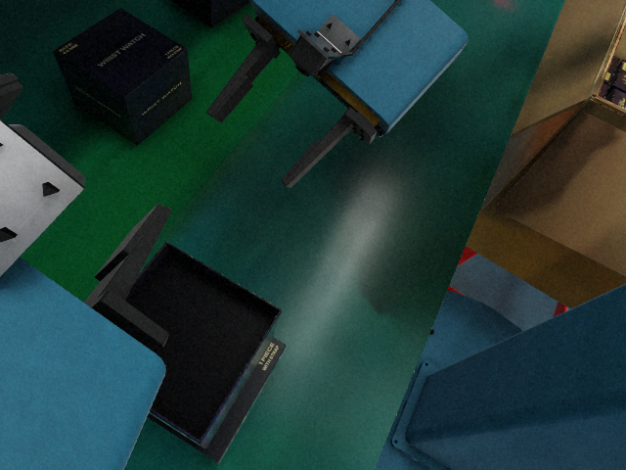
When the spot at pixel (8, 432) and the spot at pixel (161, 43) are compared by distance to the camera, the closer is the spot at pixel (8, 432).
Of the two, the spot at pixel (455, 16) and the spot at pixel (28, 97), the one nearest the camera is the spot at pixel (28, 97).
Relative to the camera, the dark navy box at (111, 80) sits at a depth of 428 millimeters.
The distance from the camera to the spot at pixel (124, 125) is 466 millimeters.
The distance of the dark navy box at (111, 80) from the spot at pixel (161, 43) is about 71 millimeters.
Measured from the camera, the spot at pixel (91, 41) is 447 millimeters away.
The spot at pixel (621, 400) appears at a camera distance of 378 millimeters.
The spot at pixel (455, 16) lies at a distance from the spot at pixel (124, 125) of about 524 millimeters.
